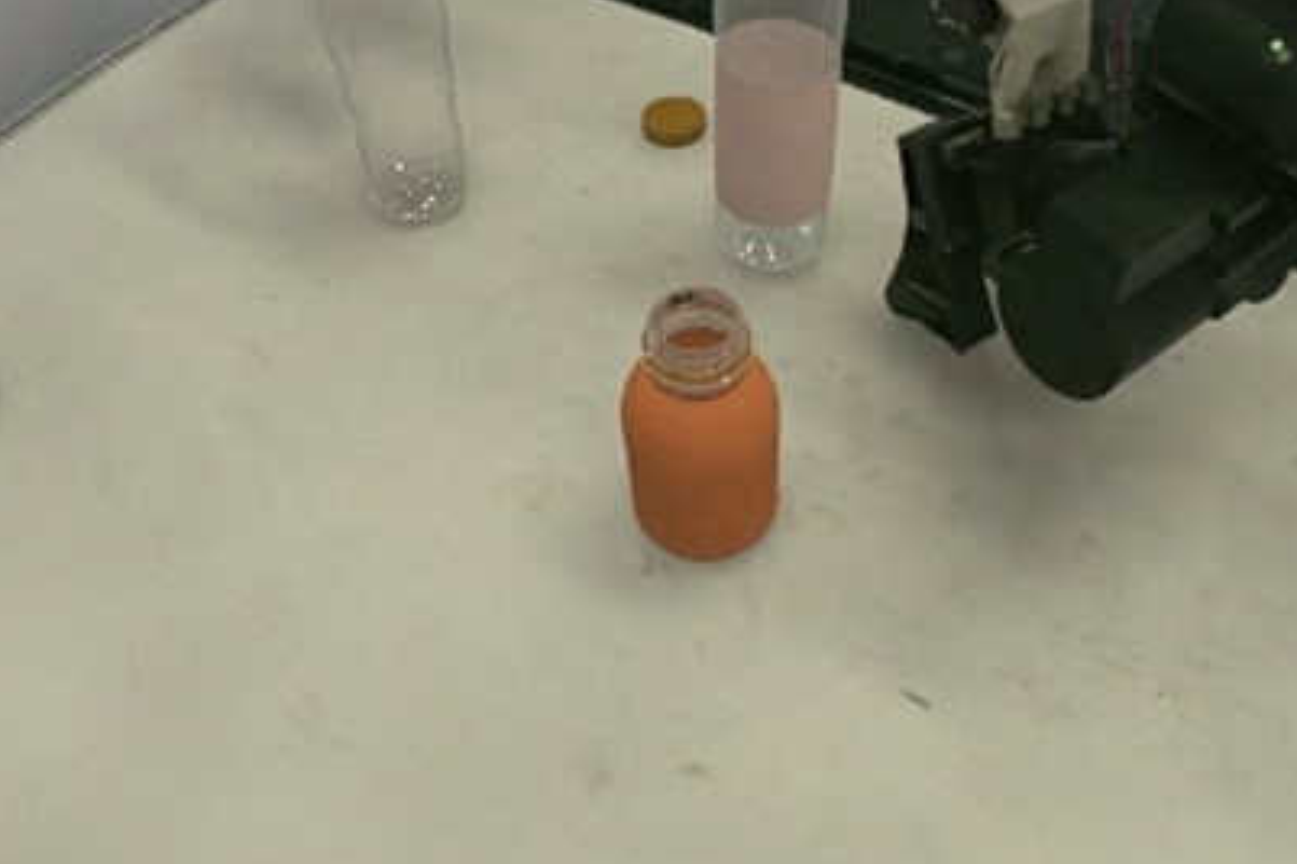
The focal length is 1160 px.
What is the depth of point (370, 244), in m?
0.62
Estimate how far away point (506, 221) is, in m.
0.63
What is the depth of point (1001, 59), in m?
0.46
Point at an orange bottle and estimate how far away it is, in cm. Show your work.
Location: (709, 422)
Endpoints: (621, 423), (779, 423)
Size in pixels = 779 - 621 = 158 px
Physical size ≈ 6.1 cm
Depth = focal length · physical size / size in pixels = 1160 · 6.1 / 158 = 44.8 cm
